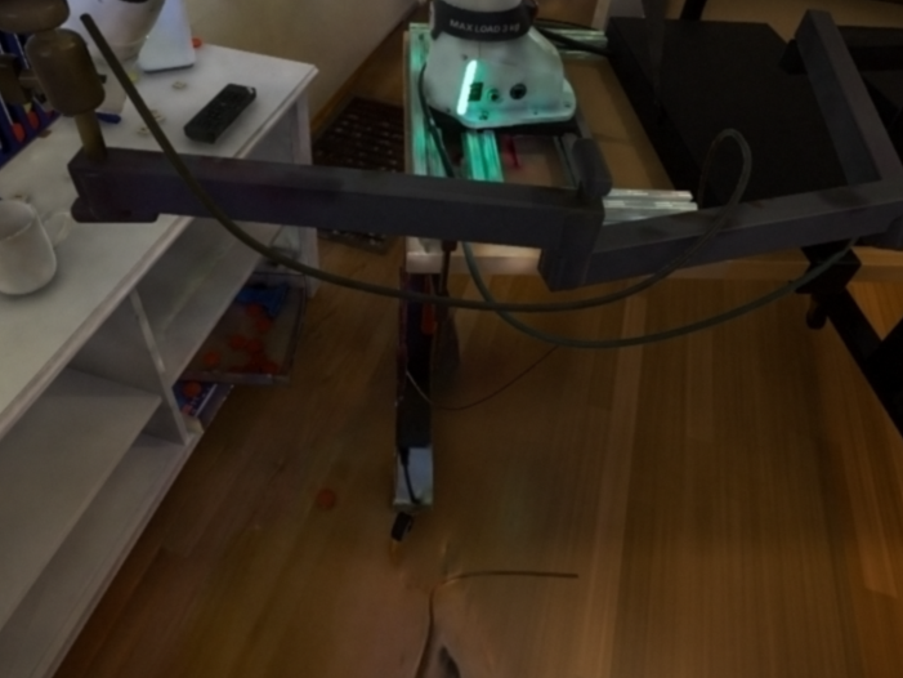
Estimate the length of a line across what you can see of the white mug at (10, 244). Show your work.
Real size ≈ 11.4 cm
Opposite edges: (0, 291), (20, 199)
Apparent size = √((20 - 0)² + (291 - 199)²) = 94 px
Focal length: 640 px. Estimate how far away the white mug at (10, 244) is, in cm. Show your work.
Distance from the camera = focal length · real size / apparent size = 640 · 11.4 / 94 = 77.6 cm
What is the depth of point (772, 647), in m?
1.140
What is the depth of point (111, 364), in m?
1.050
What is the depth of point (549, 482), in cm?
134.2
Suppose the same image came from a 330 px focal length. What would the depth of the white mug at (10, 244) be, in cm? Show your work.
Distance from the camera = focal length · real size / apparent size = 330 · 11.4 / 94 = 40.0 cm
